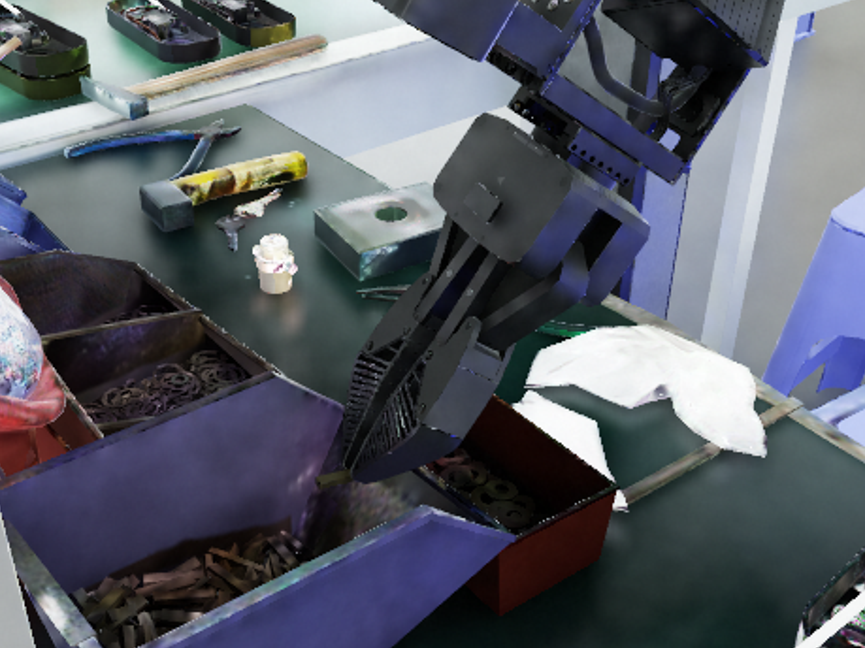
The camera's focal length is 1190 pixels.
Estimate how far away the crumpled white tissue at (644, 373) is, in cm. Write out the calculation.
Real size ≈ 13.3 cm
Endpoints: (552, 345), (753, 407)
Size in the image = sqrt((753 - 552)^2 + (407 - 345)^2) = 210 px
Distance = focal length * real size / size in the image = 1190 * 13.3 / 210 = 75.4 cm
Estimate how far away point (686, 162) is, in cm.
52.2
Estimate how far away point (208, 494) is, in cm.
57.6
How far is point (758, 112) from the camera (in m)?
1.742
